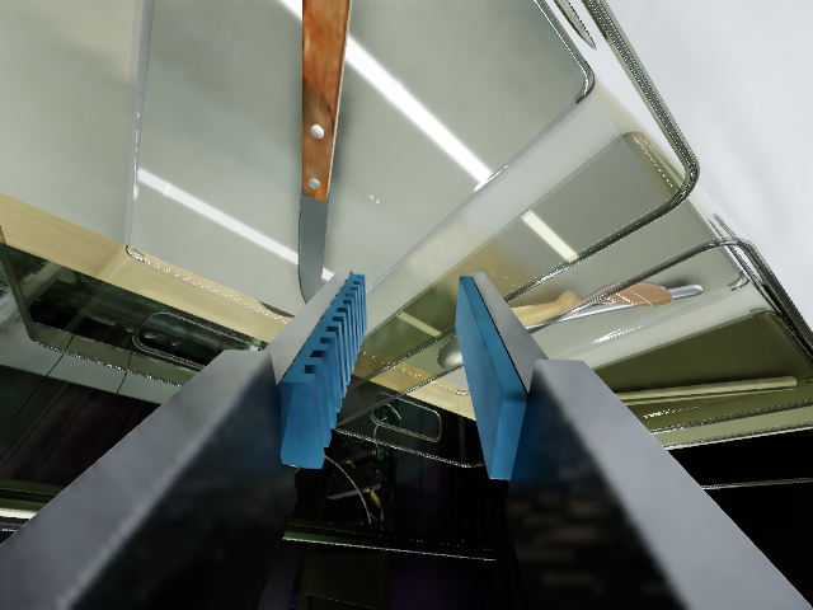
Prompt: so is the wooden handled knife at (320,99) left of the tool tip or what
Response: yes

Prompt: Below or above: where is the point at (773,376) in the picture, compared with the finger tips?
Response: below

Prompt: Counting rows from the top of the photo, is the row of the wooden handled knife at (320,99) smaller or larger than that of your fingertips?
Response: smaller

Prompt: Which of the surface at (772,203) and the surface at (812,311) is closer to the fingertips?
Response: the surface at (772,203)

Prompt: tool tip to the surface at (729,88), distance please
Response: 6.2 inches

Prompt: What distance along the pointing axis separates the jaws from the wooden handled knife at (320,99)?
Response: 2.6 inches

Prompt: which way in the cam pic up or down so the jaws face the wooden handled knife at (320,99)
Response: up

